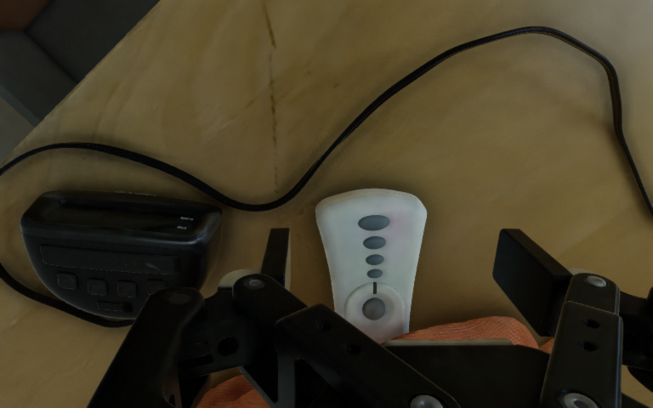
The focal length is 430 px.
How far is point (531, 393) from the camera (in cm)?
8.3
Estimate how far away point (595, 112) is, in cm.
24.8
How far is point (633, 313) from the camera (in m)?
0.113
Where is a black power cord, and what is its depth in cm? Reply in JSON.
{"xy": [296, 190], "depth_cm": 24.6}
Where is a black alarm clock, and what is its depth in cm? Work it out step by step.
Pixel: (162, 245)
Edge pixels: (114, 317), (123, 191)
Size in pixels = √((123 − 114)² + (317 − 191)²) = 126 px
Real size ≈ 7.0 cm
Distance from the camera = focal length × real size ÷ size in pixels = 430 × 7.0 ÷ 126 = 23.9 cm
